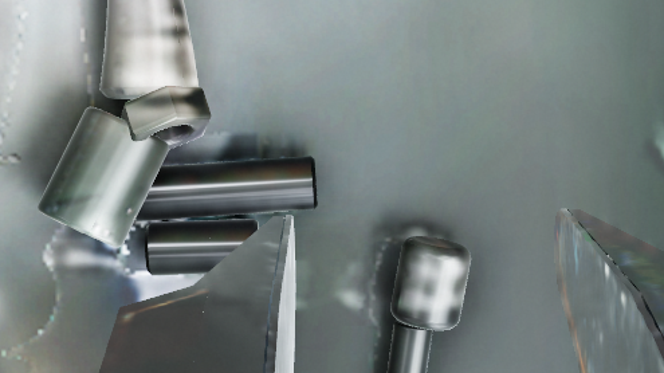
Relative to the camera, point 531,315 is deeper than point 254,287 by 12.9 centimeters.
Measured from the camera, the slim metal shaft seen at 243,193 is 22.1 centimeters away.
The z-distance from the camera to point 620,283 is 10.4 centimeters.
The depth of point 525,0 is 22.6 centimeters.
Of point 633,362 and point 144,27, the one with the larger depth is point 144,27.
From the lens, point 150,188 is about 22.1 centimeters away.
